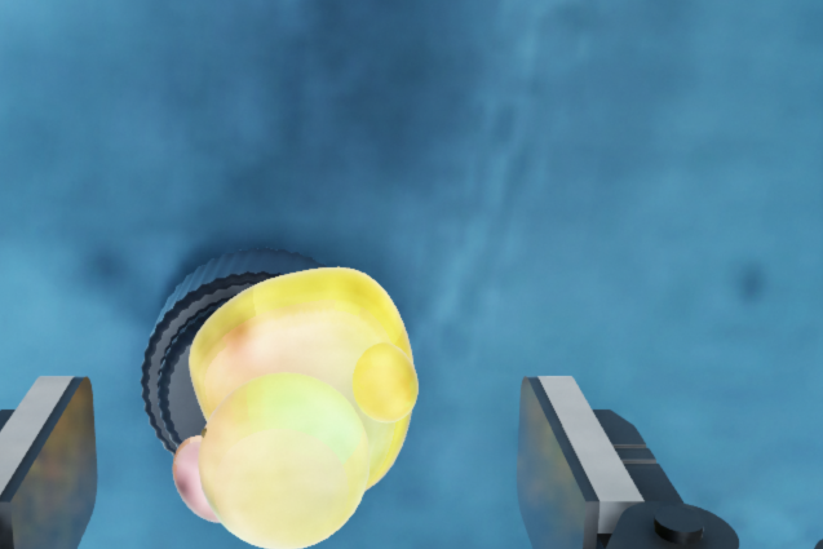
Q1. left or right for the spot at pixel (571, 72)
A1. right

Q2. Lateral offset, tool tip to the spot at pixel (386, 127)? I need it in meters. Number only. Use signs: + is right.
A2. 0.014

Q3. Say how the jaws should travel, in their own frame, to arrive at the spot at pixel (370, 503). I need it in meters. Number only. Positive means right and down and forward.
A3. (0.011, 0.034, 0.038)

